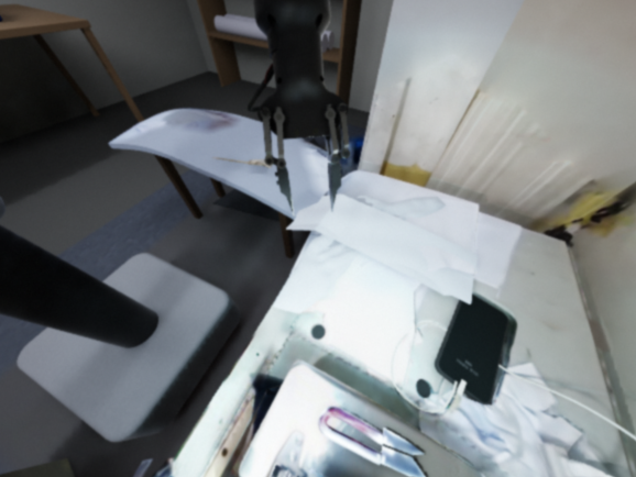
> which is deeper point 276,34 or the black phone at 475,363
black phone at 475,363
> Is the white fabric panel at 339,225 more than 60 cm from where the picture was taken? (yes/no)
no
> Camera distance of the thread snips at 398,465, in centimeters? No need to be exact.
21
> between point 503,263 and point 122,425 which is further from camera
point 122,425
